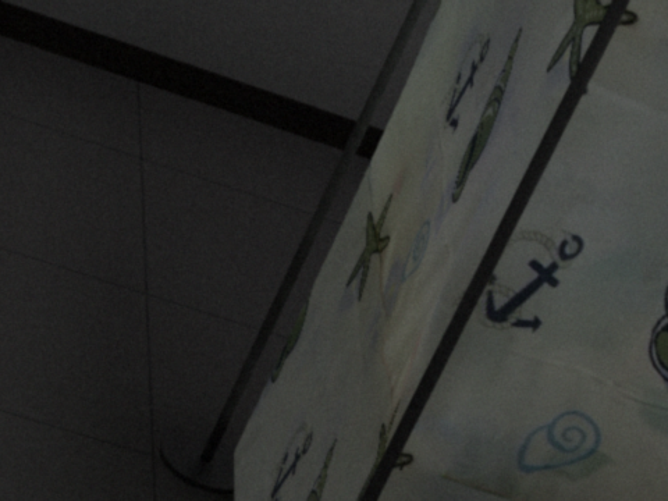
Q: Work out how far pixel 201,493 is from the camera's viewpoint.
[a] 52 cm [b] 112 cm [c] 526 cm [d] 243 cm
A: [c] 526 cm
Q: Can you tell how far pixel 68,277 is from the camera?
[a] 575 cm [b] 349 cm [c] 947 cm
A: [a] 575 cm
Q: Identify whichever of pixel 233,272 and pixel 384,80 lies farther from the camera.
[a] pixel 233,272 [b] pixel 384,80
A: [a] pixel 233,272
